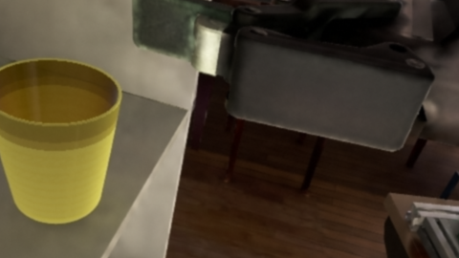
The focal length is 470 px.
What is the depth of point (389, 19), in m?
0.177
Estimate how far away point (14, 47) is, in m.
0.452
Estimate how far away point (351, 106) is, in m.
0.142
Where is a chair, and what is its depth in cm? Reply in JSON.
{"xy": [318, 152], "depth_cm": 205.1}
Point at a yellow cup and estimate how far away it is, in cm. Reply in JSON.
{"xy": [45, 131], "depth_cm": 24.2}
